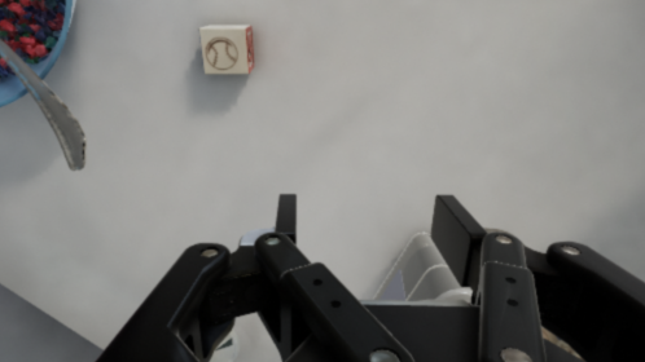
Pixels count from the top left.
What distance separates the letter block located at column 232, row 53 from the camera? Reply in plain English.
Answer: The letter block located at column 232, row 53 appears at a camera distance of 26.2 centimetres.
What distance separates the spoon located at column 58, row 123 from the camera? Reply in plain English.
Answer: The spoon located at column 58, row 123 appears at a camera distance of 20.3 centimetres.
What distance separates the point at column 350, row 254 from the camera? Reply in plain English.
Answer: The point at column 350, row 254 appears at a camera distance of 37.0 centimetres.
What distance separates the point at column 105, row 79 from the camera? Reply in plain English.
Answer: The point at column 105, row 79 appears at a camera distance of 29.5 centimetres.
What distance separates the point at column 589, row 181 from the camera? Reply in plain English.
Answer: The point at column 589, row 181 appears at a camera distance of 34.7 centimetres.
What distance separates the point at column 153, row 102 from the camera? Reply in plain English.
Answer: The point at column 153, row 102 appears at a camera distance of 30.4 centimetres.
